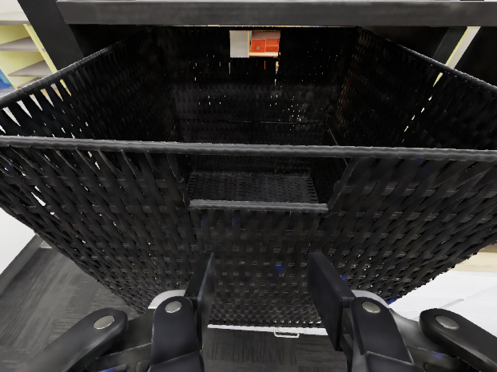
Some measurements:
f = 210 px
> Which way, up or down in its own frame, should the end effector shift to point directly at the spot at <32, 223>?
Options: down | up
up
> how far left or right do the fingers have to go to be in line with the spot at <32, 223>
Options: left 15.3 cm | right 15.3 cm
left 15.3 cm
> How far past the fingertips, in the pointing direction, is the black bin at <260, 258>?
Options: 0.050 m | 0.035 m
0.050 m
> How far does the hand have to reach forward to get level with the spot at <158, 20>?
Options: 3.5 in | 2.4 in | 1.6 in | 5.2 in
3.5 in
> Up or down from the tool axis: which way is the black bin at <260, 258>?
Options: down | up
down
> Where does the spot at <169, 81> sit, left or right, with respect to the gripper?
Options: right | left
left
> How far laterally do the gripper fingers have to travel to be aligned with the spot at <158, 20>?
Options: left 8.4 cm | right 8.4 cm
left 8.4 cm
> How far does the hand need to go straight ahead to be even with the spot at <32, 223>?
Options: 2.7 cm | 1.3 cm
2.7 cm
